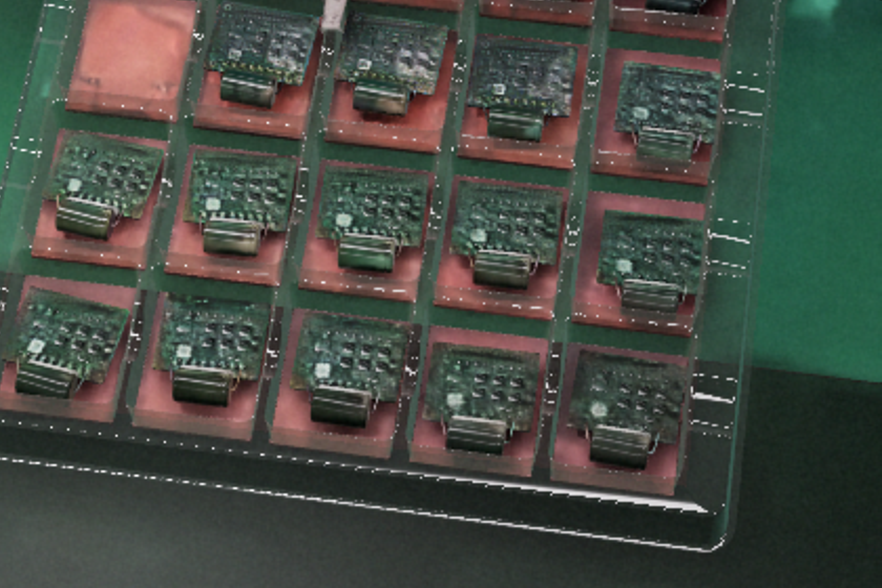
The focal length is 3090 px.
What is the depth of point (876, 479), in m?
1.445
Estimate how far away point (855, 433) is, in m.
1.457
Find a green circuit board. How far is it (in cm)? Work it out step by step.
Position in the image: (265, 45)
Edges: (210, 42), (306, 68)
Size in the image = √((306 − 210)² + (68 − 42)²) = 99 px
Real size ≈ 5.2 cm
Depth = focal length × real size / size in the image = 3090 × 5.2 / 99 = 162.3 cm
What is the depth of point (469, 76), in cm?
156.3
